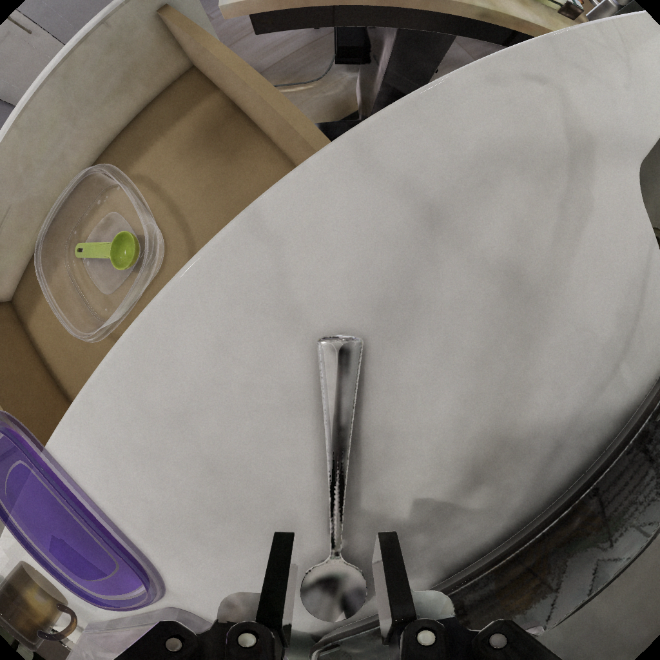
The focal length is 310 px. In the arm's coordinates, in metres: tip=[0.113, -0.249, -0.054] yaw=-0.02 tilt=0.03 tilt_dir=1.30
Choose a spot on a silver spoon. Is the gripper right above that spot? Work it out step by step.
Silver spoon: at (329, 587)
Spot straight below the gripper: (334, 525)
Offset right in the image ≈ -0.002 m
Offset up in the image ≈ -0.065 m
Image right, in the arm's axes = (cos(yaw), sin(yaw)) = (cos(-0.02), sin(-0.02)) = (1.000, -0.020)
Image up, in the arm's axes = (-sin(yaw), cos(yaw)) = (0.020, 1.000)
Move = offset right × image right + offset up × image up = -0.002 × (1.000, -0.020) + (-0.065) × (0.020, 1.000) = (-0.003, -0.065) m
New position = tip + move = (0.113, -0.249) + (-0.003, -0.065) = (0.110, -0.314) m
Distance to move = √((-0.003)² + (-0.065)²) = 0.065 m
Lined up (within 0.02 m)? 0.065 ≥ 0.02, so no
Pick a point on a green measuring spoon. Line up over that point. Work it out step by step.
Green measuring spoon: at (123, 256)
Spot straight below the gripper: (334, 525)
Offset right in the image ≈ -0.231 m
Offset up in the image ≈ 0.121 m
Image right, in the arm's axes = (cos(yaw), sin(yaw)) = (cos(-0.02), sin(-0.02)) = (1.000, -0.020)
Image up, in the arm's axes = (-sin(yaw), cos(yaw)) = (0.020, 1.000)
Move = offset right × image right + offset up × image up = -0.231 × (1.000, -0.020) + 0.121 × (0.020, 1.000) = (-0.229, 0.126) m
New position = tip + move = (0.113, -0.249) + (-0.229, 0.126) = (-0.116, -0.123) m
Distance to move = √((-0.229)² + 0.126²) = 0.261 m
Already lined up (within 0.02 m)? 0.261 ≥ 0.02, so no
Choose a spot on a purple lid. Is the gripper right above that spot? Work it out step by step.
Purple lid: at (123, 573)
Spot straight below the gripper: (334, 525)
Offset right in the image ≈ -0.141 m
Offset up in the image ≈ -0.094 m
Image right, in the arm's axes = (cos(yaw), sin(yaw)) = (cos(-0.02), sin(-0.02)) = (1.000, -0.020)
Image up, in the arm's axes = (-sin(yaw), cos(yaw)) = (0.020, 1.000)
Move = offset right × image right + offset up × image up = -0.141 × (1.000, -0.020) + (-0.094) × (0.020, 1.000) = (-0.143, -0.091) m
New position = tip + move = (0.113, -0.249) + (-0.143, -0.091) = (-0.030, -0.340) m
Distance to move = √((-0.143)² + (-0.091)²) = 0.169 m
Lined up (within 0.02 m)? 0.169 ≥ 0.02, so no
